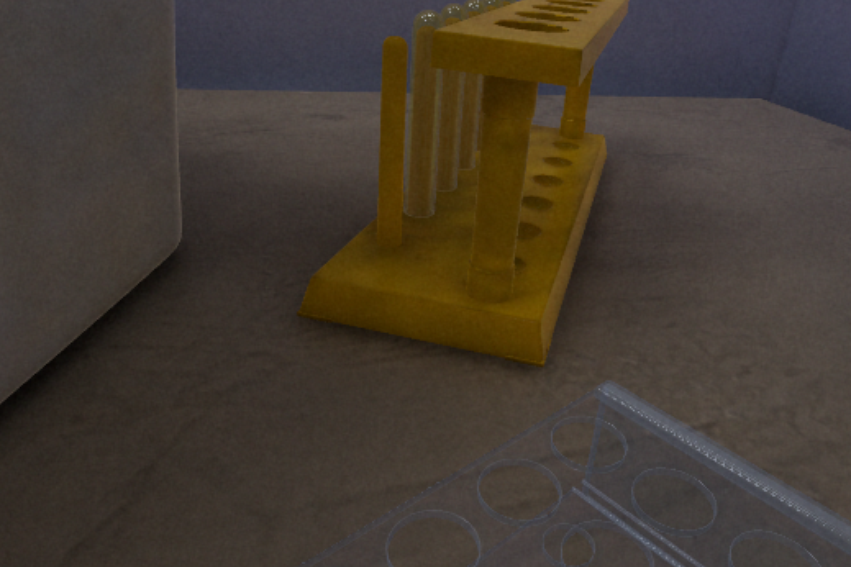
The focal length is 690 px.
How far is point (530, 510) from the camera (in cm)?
15.4
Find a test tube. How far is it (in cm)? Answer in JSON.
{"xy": [430, 81], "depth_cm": 24.3}
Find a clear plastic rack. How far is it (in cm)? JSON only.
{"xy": [651, 484], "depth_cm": 14.1}
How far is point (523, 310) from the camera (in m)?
0.207
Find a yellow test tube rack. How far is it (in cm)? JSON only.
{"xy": [536, 184], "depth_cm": 31.3}
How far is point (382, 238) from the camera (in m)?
0.237
